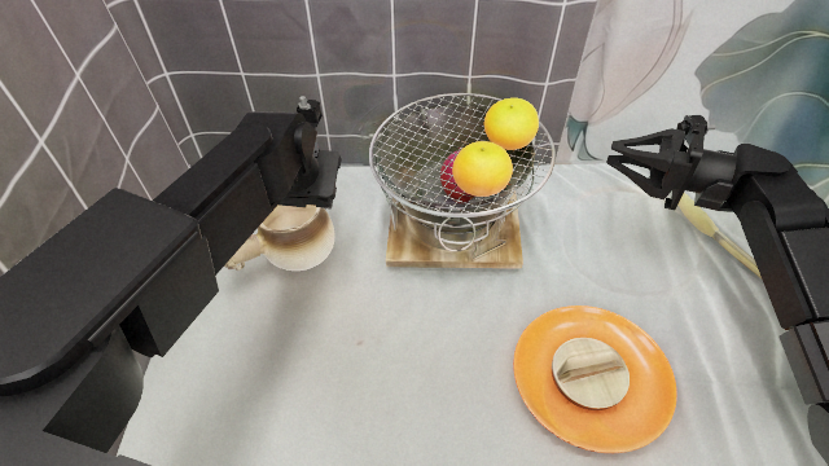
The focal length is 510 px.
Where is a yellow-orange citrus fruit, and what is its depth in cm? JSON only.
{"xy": [509, 133], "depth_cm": 67.5}
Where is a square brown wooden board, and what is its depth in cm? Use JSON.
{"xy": [424, 255], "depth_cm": 77.4}
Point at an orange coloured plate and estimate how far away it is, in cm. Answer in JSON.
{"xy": [613, 431], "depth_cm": 61.3}
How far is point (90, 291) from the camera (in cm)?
33.6
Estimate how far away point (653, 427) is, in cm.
60.7
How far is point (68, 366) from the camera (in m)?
0.314
